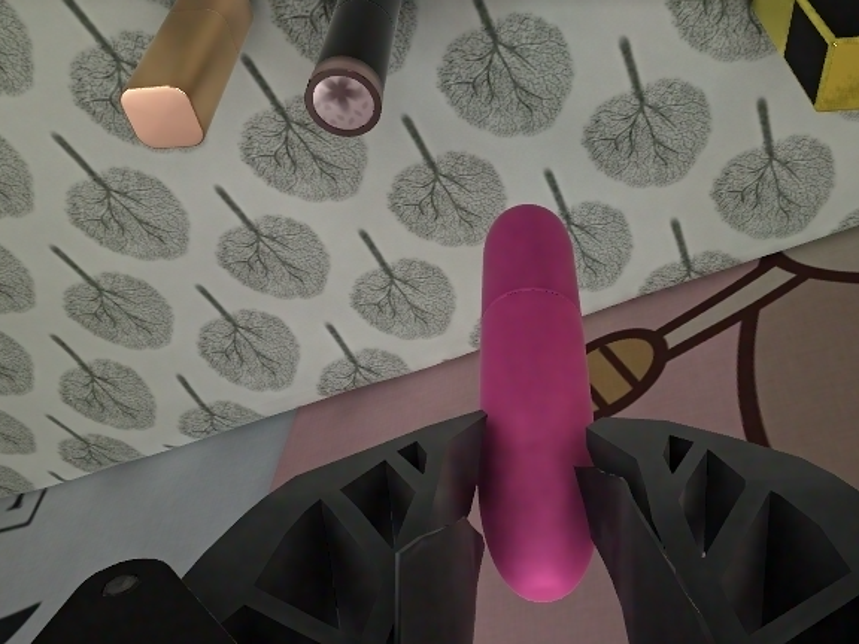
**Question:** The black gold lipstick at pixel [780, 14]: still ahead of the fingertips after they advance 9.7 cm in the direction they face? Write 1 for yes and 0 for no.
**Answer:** 1

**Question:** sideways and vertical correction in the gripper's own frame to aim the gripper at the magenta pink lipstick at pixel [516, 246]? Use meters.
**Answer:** Move the gripper 0.003 m to the left and 0.027 m up.

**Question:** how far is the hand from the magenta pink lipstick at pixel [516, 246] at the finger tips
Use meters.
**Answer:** 0.044 m, roughly.

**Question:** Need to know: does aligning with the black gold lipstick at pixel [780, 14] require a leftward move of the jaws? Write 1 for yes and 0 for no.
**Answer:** 0

